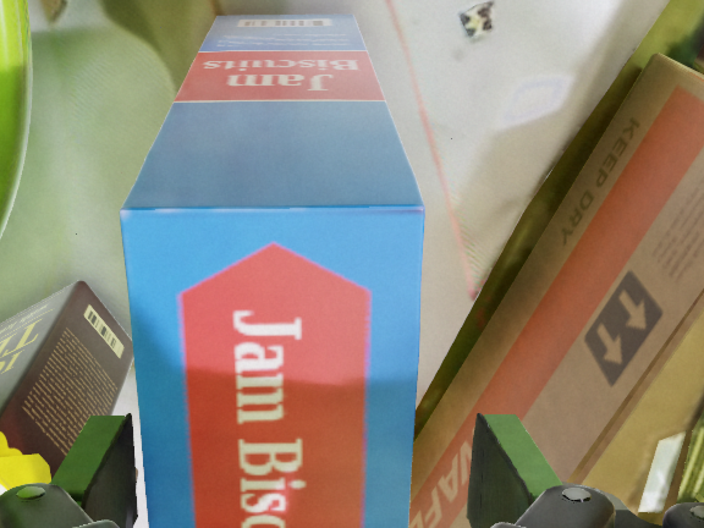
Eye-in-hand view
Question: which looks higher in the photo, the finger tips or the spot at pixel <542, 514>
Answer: the finger tips

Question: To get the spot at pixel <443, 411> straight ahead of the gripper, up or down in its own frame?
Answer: down

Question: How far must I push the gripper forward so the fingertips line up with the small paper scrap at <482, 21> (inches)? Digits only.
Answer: 6.0

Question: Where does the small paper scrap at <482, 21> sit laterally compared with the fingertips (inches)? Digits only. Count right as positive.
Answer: 2.6

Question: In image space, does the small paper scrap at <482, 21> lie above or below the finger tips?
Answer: above

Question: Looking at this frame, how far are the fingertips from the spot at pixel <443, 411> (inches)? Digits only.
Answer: 8.9

